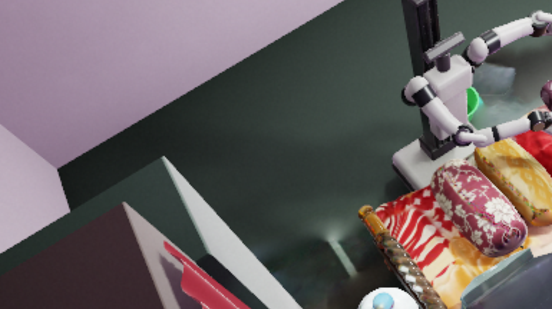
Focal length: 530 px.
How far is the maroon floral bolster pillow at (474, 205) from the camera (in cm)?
225.1
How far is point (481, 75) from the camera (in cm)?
330.7
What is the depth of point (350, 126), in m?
3.332
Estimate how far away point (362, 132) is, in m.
3.289
